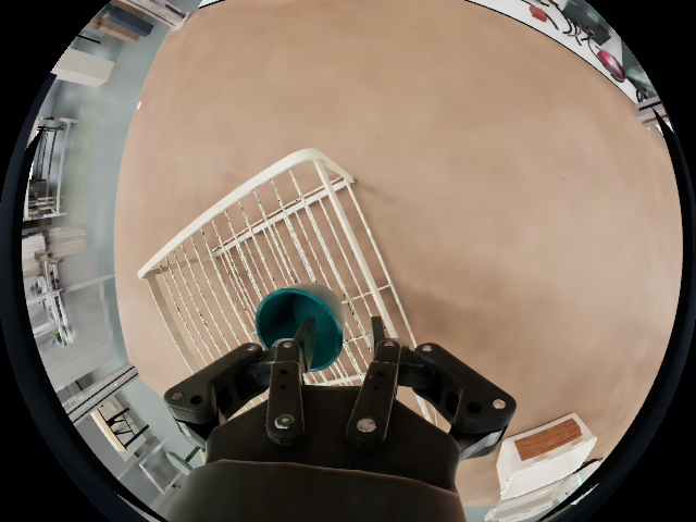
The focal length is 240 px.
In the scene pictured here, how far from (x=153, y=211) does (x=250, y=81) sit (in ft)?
1.119

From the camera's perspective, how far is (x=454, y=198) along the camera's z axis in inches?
11.82

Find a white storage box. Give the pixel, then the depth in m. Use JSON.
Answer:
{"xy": [533, 461], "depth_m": 0.257}

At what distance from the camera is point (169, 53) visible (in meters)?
0.332

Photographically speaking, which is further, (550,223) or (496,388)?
(550,223)

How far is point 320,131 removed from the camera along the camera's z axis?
0.316 meters

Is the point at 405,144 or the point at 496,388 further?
the point at 405,144

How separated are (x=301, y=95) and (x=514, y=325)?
491 millimetres

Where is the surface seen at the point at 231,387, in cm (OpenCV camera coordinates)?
(-5.4, 5.9, 9.4)

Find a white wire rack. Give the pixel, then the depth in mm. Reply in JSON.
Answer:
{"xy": [297, 159], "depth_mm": 158}

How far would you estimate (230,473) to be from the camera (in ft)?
0.091

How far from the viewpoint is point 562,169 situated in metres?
0.252

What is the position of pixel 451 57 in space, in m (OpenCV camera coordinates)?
(0.157, -0.309, 0.252)

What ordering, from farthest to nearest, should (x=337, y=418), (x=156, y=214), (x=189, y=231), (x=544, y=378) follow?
(x=156, y=214) > (x=544, y=378) > (x=189, y=231) > (x=337, y=418)

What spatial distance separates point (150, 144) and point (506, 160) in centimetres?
69.7

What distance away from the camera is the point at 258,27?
0.952 feet

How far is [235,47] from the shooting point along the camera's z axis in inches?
12.05

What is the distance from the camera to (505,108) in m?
0.255

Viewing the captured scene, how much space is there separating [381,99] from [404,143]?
7.5 cm
